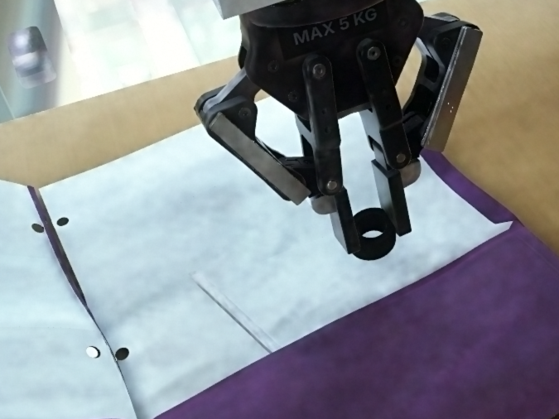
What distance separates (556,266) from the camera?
40.4cm

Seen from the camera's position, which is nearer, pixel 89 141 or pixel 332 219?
pixel 332 219

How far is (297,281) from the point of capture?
16.72 inches

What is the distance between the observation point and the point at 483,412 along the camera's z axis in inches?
13.79

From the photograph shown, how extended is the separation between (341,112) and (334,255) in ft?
0.365

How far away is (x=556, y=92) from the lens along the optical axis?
51.3cm

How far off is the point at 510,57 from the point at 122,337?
0.331 meters

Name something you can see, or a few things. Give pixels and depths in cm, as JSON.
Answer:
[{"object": "black ring", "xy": [373, 247], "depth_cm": 38.7}]

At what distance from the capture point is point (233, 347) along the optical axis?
1.305 feet

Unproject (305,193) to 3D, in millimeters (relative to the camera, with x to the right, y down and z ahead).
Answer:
(12, -7, 354)

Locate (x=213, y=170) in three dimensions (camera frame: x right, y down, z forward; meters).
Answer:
(-0.042, -0.025, 0.487)

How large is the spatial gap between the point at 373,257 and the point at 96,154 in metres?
0.224

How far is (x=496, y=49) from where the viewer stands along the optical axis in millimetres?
551

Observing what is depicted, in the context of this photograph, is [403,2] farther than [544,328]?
No

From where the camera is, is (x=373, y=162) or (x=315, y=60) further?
(x=373, y=162)

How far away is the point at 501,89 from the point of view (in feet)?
1.707

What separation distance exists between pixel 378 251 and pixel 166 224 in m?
0.137

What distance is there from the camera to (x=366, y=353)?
38.3 cm
